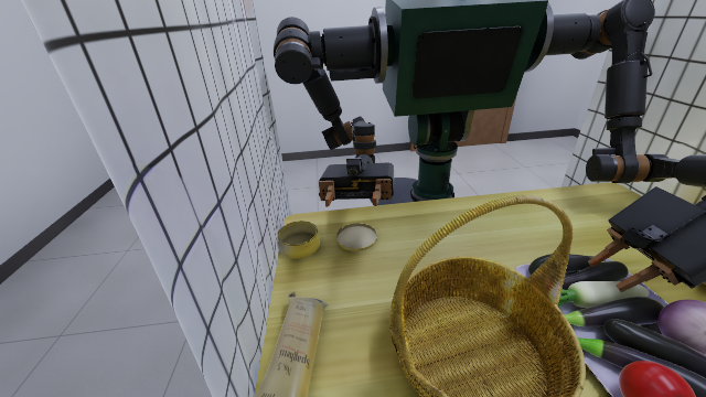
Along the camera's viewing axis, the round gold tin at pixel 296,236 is 756 millimetres out.
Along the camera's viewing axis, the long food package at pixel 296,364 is 430 millimetres out.
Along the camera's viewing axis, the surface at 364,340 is 509 millimetres out.
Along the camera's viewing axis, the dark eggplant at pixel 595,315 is 493 millimetres out.
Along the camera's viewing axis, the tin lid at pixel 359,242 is 724 millimetres out.
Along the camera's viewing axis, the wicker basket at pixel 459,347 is 479 millimetres out.
